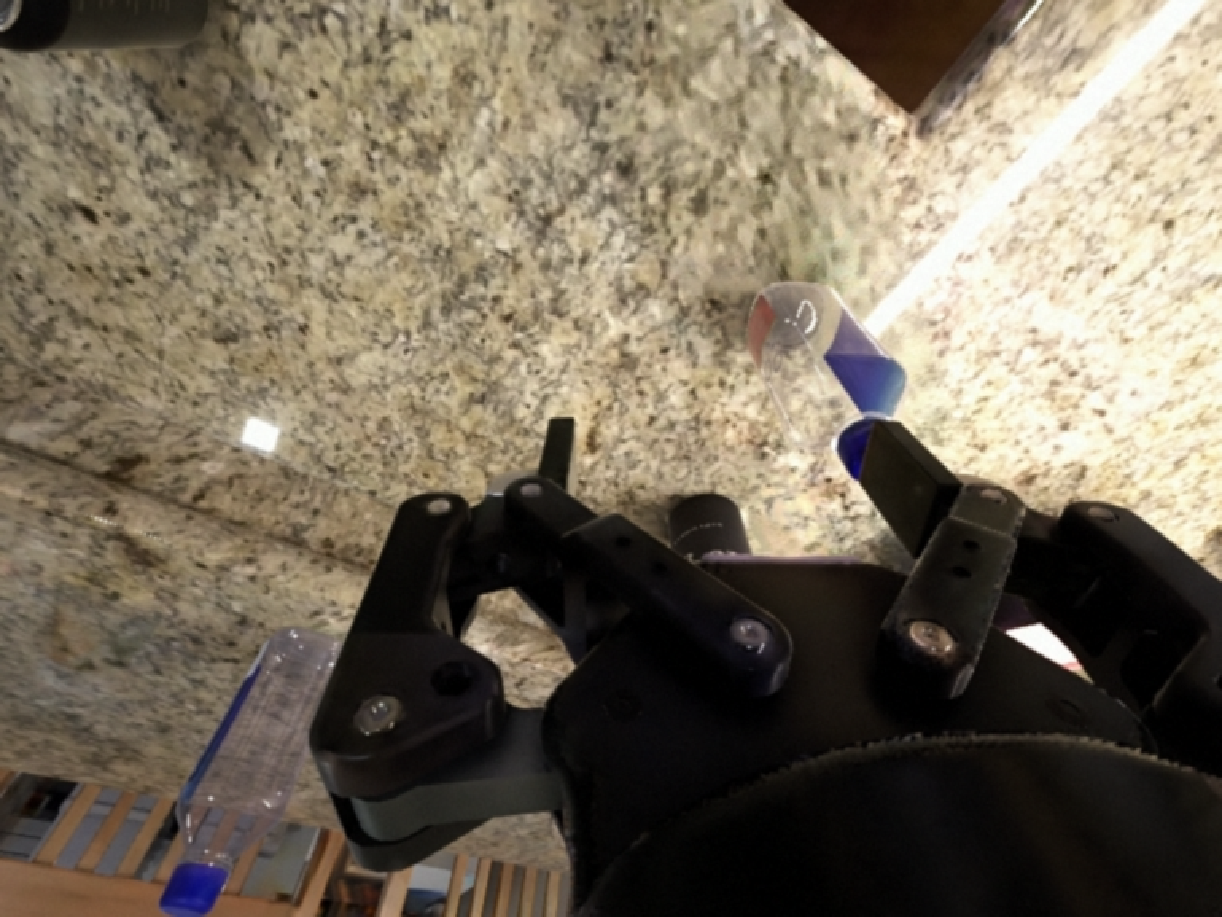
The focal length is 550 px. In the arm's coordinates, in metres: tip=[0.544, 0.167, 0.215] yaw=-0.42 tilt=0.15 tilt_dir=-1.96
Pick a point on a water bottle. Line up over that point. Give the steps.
Water bottle: pixel (233, 807)
Where the gripper would land: (657, 219)
Offset right in the picture ≈ -0.269 m
Offset up in the picture ≈ -0.300 m
Picture right, in the arm's axes = (cos(yaw), sin(yaw)) = (cos(-0.42), sin(-0.42)) = (0.913, -0.408)
Picture up, in the arm's axes = (-sin(yaw), cos(yaw)) = (0.408, 0.913)
Move = offset right · picture right + offset up · picture up = -0.269 · (0.913, -0.408) + (-0.300) · (0.408, 0.913) = (-0.368, -0.164) m
New position = tip + move = (0.544, 0.167) + (-0.368, -0.164) = (0.176, 0.003) m
Length of the move = √((-0.368)² + (-0.164)²) = 0.403 m
Already lined up (within 0.02 m)? 0.403 ≥ 0.02, so no
